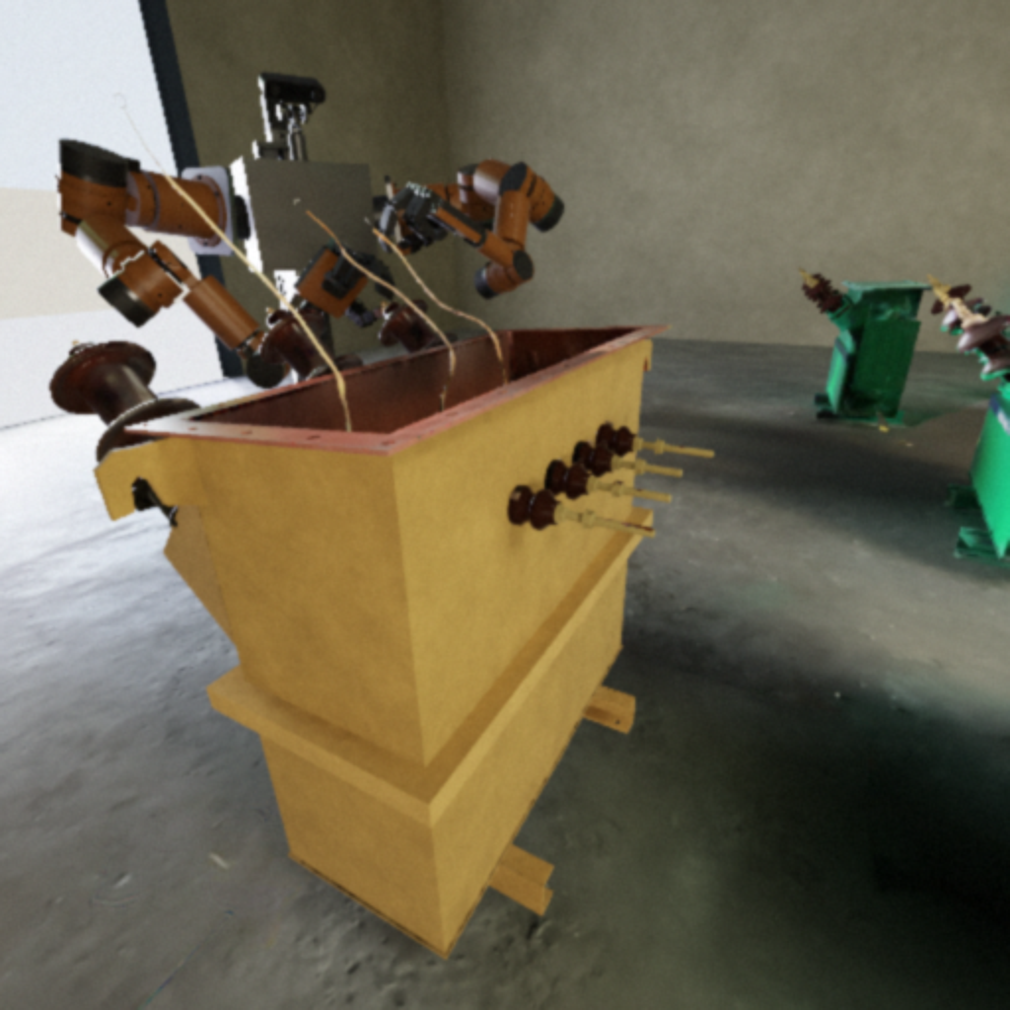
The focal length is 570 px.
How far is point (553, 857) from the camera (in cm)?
98.2
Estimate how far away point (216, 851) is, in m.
1.004
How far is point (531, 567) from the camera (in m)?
0.800
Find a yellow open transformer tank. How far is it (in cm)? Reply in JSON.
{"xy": [385, 592], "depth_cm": 55.5}
